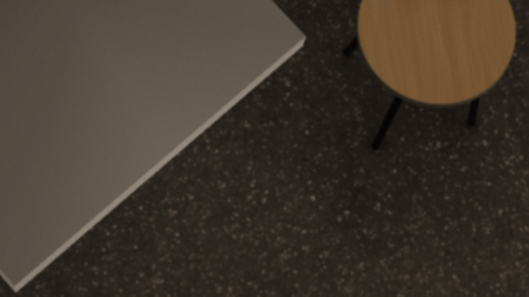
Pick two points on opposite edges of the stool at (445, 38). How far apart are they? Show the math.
Actual span: about 33.6 cm
Opposite edges: (363, 60), (515, 21)
Apparent span = sqrt((515 - 363)^2 + (60 - 21)^2) = 157 px
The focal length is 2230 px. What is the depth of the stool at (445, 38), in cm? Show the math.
Depth = focal length * actual span / apparent span = 2230 * 33.6 / 157 = 477.2 cm
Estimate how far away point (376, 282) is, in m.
4.960
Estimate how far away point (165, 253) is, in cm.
496.1
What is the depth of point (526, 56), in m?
5.161
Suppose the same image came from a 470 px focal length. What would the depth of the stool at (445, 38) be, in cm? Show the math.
Depth = focal length * actual span / apparent span = 470 * 33.6 / 157 = 100.6 cm
